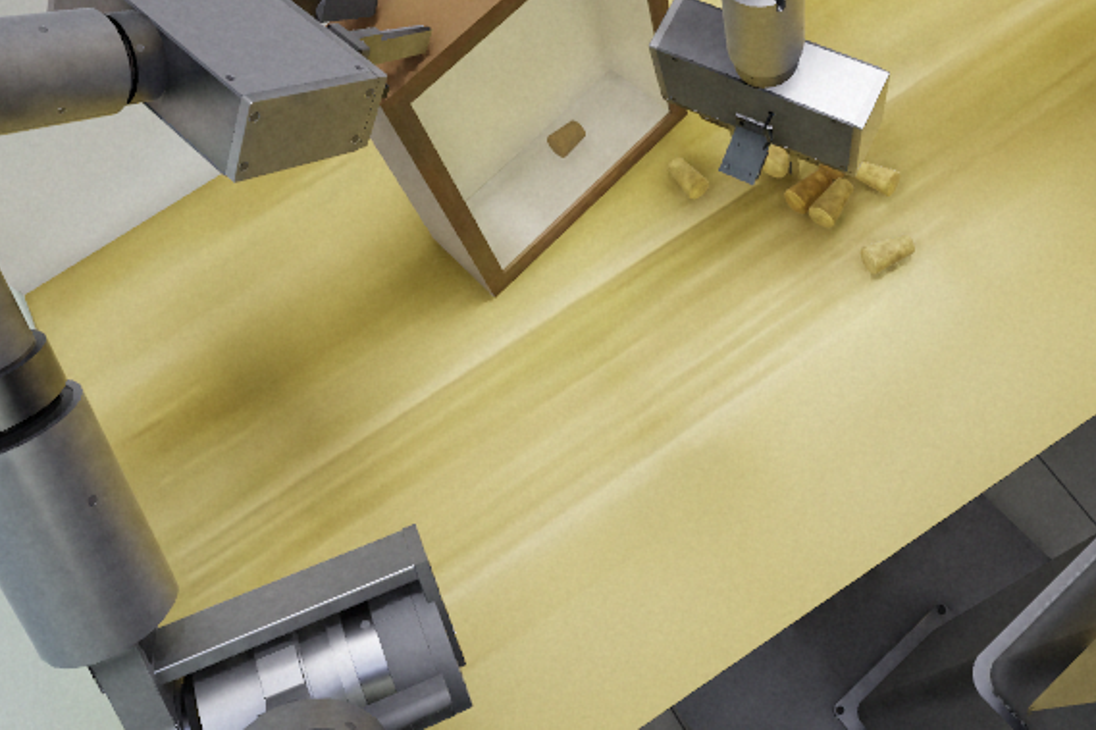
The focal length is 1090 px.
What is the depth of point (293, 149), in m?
0.512
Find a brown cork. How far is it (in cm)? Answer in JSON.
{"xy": [817, 182], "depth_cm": 85.0}
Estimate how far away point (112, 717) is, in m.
0.690
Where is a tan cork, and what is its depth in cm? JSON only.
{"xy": [883, 259], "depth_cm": 81.7}
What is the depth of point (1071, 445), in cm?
148.7
